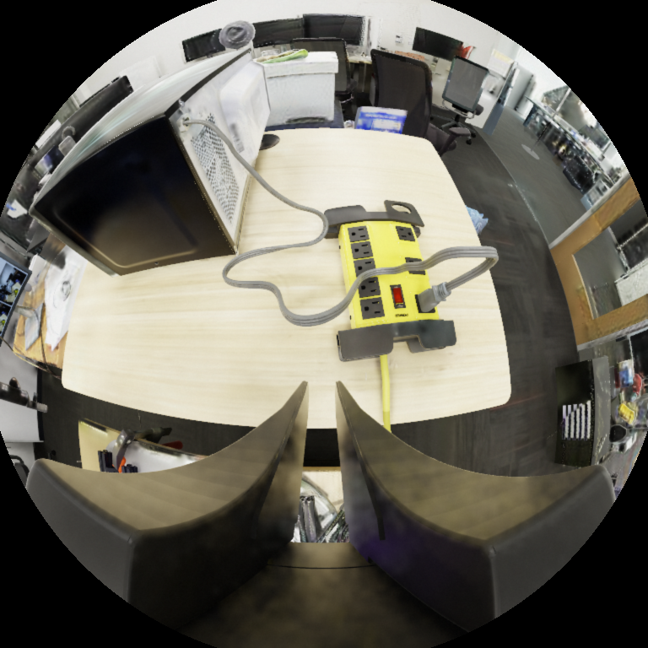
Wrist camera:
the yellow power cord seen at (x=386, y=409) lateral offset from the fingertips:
8 centimeters right
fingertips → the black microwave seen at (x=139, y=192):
28 centimeters
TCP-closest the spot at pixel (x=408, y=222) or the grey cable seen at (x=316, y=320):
the grey cable seen at (x=316, y=320)
